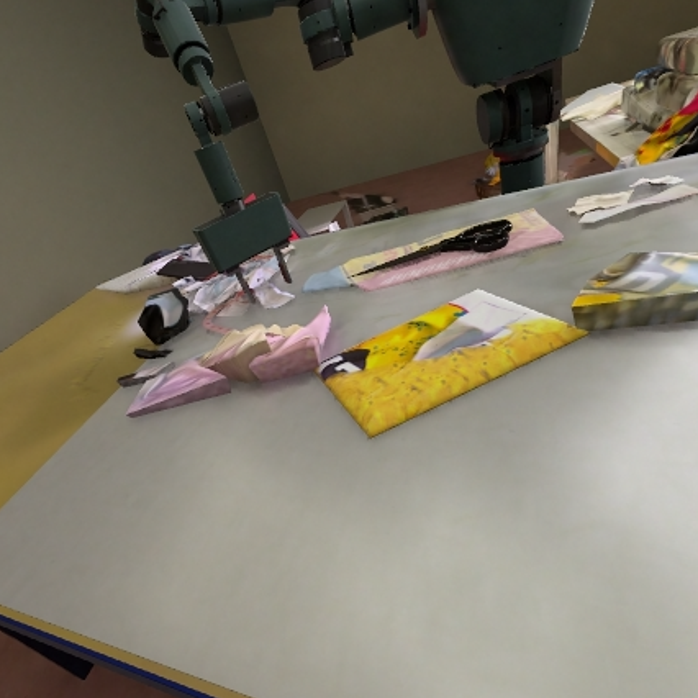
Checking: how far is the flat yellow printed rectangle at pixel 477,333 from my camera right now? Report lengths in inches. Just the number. 19.6
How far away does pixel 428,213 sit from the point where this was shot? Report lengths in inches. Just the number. 36.3
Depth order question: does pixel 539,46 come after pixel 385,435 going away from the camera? Yes.
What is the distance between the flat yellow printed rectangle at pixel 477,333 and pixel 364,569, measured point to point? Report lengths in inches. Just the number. 11.6
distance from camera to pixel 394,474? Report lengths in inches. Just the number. 14.9
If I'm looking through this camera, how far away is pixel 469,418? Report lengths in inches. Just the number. 16.0
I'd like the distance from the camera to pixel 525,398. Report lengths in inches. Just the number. 16.1
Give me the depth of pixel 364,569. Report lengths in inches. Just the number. 12.3
